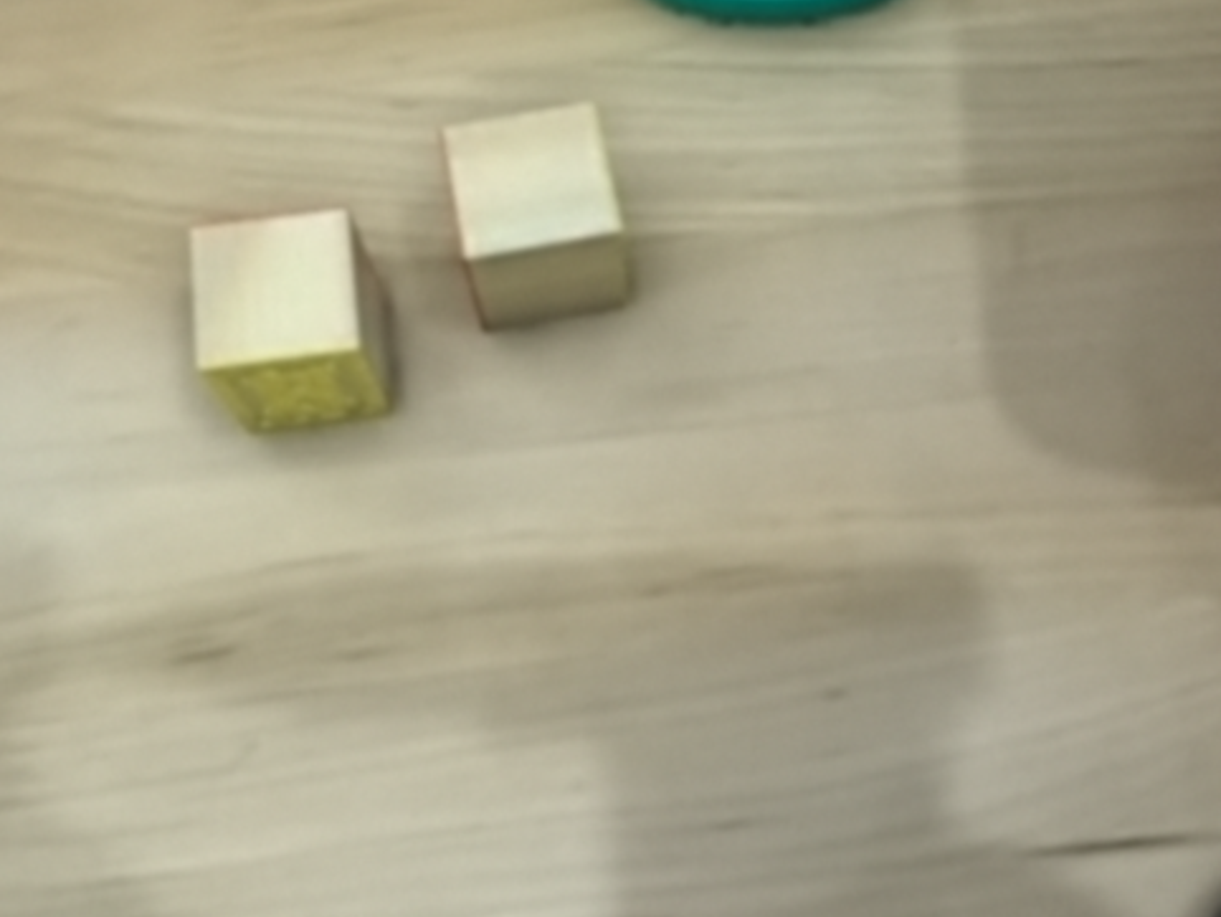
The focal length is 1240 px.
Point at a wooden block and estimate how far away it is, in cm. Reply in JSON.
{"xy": [538, 241], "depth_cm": 23.1}
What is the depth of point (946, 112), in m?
0.275
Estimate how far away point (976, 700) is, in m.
0.237
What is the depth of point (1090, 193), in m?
0.269
